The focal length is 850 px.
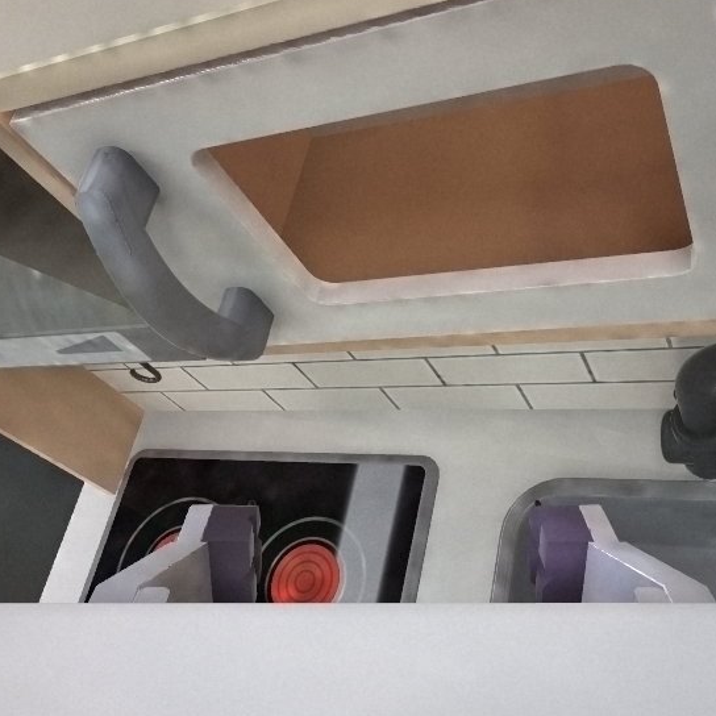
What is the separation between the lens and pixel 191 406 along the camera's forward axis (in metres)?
0.704

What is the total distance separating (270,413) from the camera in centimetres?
67.3

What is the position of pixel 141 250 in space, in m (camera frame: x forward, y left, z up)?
(0.243, 0.061, 0.030)

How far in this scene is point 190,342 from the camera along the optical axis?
0.265 meters

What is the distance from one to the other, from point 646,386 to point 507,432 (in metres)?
0.101

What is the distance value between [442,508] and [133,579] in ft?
1.394

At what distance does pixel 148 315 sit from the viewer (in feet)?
0.833

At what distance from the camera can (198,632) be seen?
0.422ft

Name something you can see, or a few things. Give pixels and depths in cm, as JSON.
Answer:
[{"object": "faucet", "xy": [700, 403], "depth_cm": 43.1}]

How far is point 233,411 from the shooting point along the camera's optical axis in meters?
0.692

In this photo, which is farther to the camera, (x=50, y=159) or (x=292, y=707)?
(x=50, y=159)

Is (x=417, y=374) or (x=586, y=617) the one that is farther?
(x=417, y=374)

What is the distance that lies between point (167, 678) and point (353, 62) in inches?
5.37

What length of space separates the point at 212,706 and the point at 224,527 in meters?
0.061

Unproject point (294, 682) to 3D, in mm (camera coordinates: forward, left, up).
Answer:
(119, 9, -46)

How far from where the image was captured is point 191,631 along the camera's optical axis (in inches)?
5.07

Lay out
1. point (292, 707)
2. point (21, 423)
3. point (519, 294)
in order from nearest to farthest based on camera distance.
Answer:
point (292, 707) → point (519, 294) → point (21, 423)

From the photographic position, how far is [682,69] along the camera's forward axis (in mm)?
176
